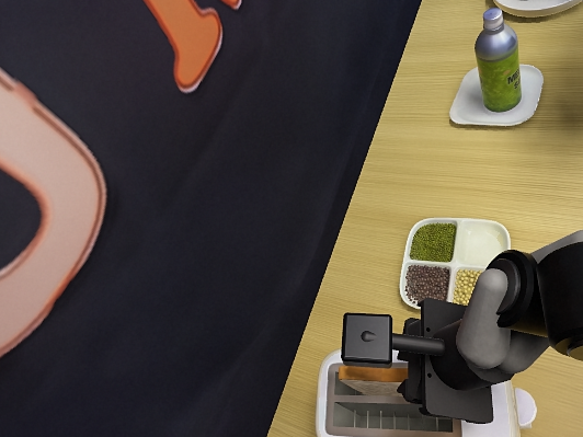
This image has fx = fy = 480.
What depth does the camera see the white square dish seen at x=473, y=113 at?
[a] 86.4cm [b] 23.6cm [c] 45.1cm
[a]
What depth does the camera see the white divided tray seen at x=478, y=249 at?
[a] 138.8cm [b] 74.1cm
[b]
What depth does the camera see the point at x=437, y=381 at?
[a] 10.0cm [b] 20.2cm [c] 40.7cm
[c]
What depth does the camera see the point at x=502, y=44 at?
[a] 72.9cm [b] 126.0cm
[a]
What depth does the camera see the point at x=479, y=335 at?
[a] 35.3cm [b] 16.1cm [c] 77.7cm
[a]
